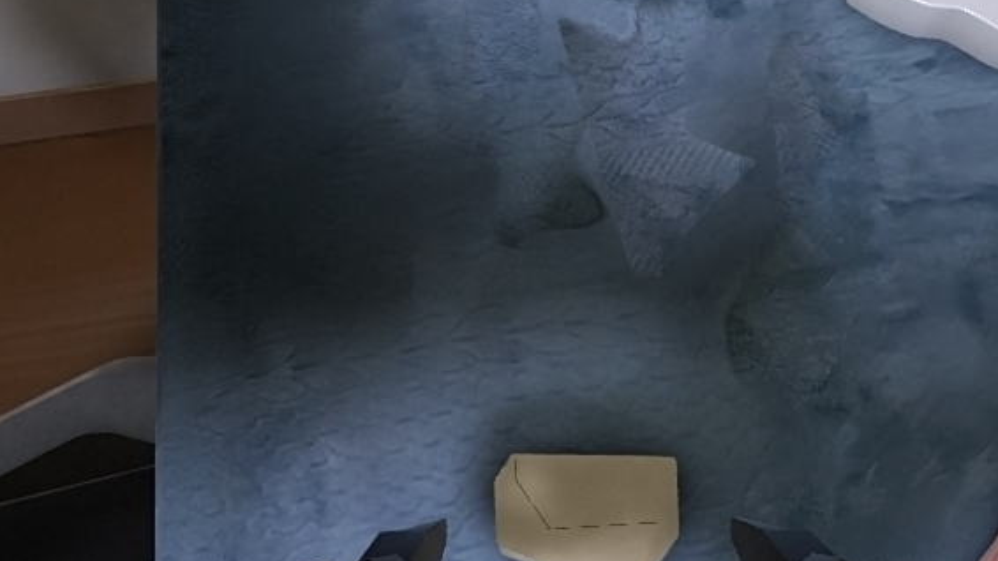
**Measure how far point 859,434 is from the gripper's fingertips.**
About 117 mm

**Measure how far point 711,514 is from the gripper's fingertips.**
About 62 mm

